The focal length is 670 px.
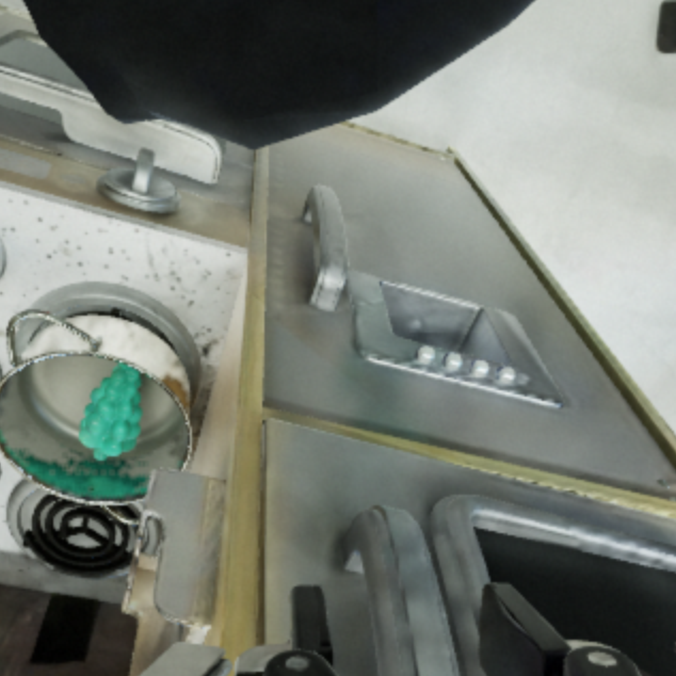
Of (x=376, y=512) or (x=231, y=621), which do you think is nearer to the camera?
(x=231, y=621)

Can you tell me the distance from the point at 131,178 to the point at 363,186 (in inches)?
11.42

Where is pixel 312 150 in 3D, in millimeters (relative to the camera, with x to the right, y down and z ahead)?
(-31, -194, 776)

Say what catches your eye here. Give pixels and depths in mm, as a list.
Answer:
- teal toy (114,395): 445 mm

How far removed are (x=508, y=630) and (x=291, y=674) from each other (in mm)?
56

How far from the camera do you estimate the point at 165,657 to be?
10.4 centimetres

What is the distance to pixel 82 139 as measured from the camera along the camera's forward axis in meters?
0.545

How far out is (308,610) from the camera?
5.44 inches

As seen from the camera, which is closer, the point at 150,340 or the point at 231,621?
the point at 231,621

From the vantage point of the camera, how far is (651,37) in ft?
3.204

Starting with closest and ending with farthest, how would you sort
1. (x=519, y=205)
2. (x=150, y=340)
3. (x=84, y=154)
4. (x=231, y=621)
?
(x=231, y=621)
(x=150, y=340)
(x=84, y=154)
(x=519, y=205)

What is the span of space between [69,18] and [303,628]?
0.424 ft

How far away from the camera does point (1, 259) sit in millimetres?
441

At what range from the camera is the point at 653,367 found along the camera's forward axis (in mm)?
1228

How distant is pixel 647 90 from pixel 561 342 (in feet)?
2.067

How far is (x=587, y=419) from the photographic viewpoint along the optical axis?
0.427 metres

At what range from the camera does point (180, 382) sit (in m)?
0.442

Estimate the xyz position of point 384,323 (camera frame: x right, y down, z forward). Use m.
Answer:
(0.029, -0.006, 0.444)
